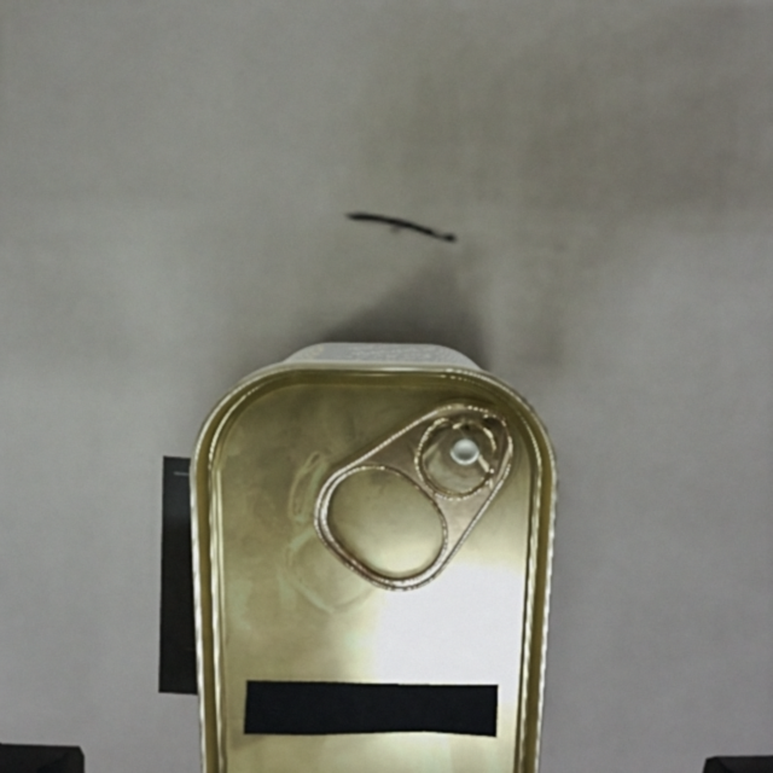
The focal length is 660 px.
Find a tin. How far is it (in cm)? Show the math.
Location: (368, 453)
Edge pixels: (193, 558), (552, 558)
Apparent size = 552 − 193 = 359 px
Actual size ≈ 5.6 cm
Depth = focal length × actual size / apparent size = 660 × 5.6 / 359 = 10.3 cm
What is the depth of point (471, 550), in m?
0.105
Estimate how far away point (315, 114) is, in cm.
13.9
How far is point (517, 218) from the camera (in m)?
0.142
